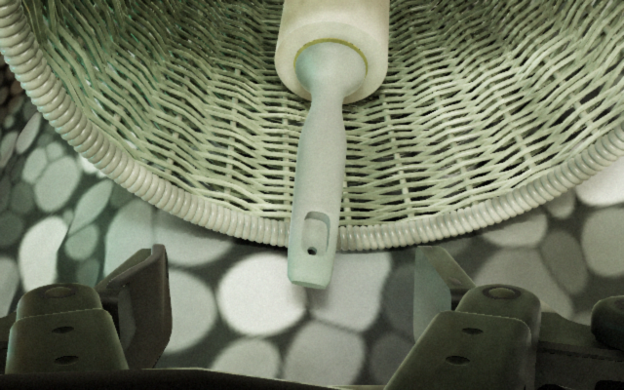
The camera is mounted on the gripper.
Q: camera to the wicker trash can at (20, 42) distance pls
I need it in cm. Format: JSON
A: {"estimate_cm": 22.4}
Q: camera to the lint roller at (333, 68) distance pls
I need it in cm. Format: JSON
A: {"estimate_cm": 33.1}
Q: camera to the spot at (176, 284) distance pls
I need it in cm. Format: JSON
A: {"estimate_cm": 31.4}
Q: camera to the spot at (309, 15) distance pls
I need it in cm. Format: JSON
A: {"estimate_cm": 33.0}
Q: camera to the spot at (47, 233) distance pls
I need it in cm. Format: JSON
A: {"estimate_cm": 38.7}
